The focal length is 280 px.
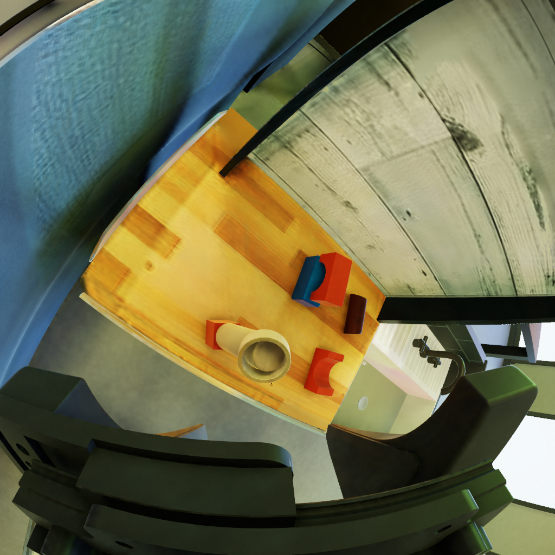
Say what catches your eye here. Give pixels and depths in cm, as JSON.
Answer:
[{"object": "brown cylinder", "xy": [354, 323], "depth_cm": 38.9}, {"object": "ring", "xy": [247, 371], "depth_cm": 20.5}, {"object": "red block", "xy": [334, 290], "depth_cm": 32.5}, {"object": "red cube", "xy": [212, 328], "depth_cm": 28.4}]

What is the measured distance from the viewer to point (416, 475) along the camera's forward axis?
57 mm

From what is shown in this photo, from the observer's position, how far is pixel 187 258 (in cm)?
29.8

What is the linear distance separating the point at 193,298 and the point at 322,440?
3.482 ft

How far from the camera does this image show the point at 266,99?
0.989 meters

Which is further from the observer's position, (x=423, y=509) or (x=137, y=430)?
(x=137, y=430)

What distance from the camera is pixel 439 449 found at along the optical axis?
0.050 m

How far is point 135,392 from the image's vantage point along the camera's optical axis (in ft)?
2.354

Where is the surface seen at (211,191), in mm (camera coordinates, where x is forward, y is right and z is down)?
(314, -78, -101)

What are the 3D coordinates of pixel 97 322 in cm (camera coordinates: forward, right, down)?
(67.6, -50.9, 12.6)

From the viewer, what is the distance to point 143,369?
2.417 ft

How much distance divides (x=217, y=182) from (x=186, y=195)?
4.2cm

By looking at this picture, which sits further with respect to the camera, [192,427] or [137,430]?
[137,430]

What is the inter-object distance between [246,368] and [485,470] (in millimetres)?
189

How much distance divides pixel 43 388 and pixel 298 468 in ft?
4.081

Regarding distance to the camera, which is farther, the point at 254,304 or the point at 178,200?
the point at 254,304

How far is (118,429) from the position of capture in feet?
0.108

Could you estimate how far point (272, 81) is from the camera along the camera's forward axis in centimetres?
100.8
